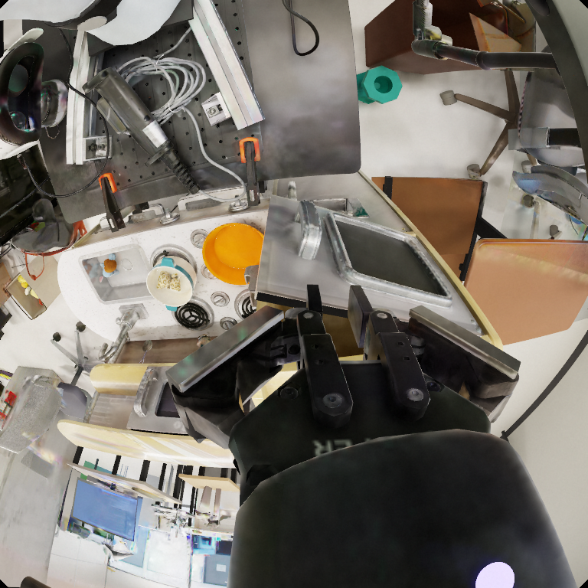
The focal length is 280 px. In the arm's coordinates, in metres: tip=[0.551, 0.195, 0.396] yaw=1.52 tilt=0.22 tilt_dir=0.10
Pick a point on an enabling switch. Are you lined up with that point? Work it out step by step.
Enabling switch: at (123, 102)
Where the gripper would land: (304, 173)
Error right in the picture: about -0.256 m
Error up in the picture: about 0.146 m
Picture right, in the arm's axes = (cos(yaw), sin(yaw)) = (cos(1.52), sin(1.52)) = (0.051, 0.999)
Picture up, in the arm's axes = (-sin(yaw), cos(yaw)) = (-0.999, 0.051)
Move = error right * picture right + error up * picture up = -0.256 * (0.051, 0.999) + 0.146 * (-0.999, 0.051) = (-0.159, -0.248) m
New position = tip + move = (0.551, 0.195) + (-0.159, -0.248) = (0.392, -0.053) m
Length of the move = sqrt((-0.159)^2 + (-0.248)^2) = 0.295 m
Lined up (within 0.02 m)? 0.295 >= 0.02, so no
